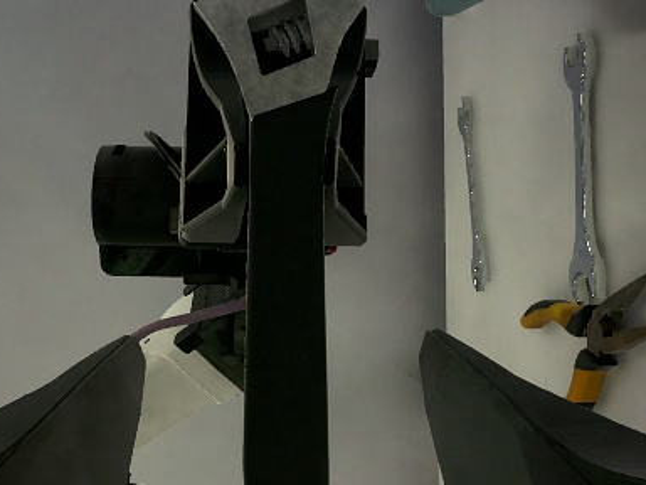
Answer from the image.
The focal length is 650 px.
Along the gripper's pointing direction, the adjustable wrench at (286, 142) lies ahead of the fingertips by 0.052m.
The spot at (643, 177) sits 0.275m from the gripper's fingertips.
Projected onto the approach axis, the distance from the fingertips to the silver open end wrench at (579, 263) comes to 0.169m.
